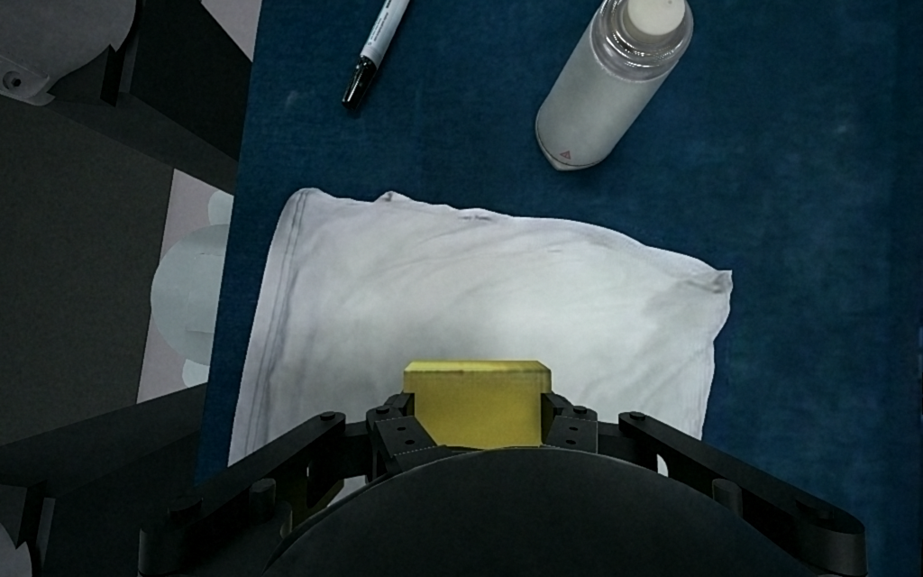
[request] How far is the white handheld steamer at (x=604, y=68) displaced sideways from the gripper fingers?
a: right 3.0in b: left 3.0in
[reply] a
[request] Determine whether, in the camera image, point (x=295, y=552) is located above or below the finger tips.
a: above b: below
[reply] b
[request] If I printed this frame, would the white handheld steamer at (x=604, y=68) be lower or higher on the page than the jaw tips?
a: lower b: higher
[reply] b
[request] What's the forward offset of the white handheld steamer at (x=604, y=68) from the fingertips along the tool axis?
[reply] 0.4in
